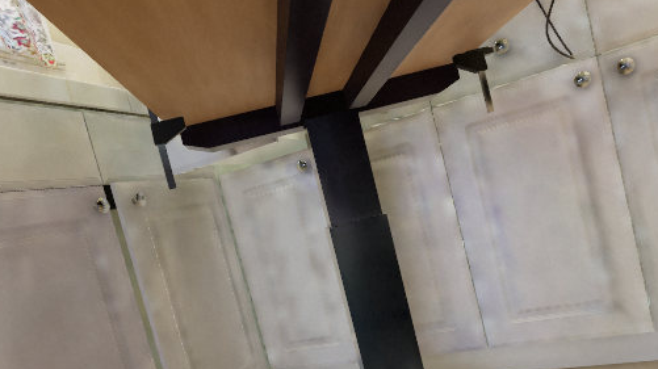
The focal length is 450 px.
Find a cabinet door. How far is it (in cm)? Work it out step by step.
Position in the image: (532, 155)
Edge pixels: (514, 82), (568, 340)
Apparent span = √((568 - 514)² + (340 - 82)²) = 264 px
True span ≈ 59.3 cm
Distance from the camera = focal length · true span / apparent span = 450 · 59.3 / 264 = 101.1 cm
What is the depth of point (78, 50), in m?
1.734
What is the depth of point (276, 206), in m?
1.242
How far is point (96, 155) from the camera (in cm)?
92.3
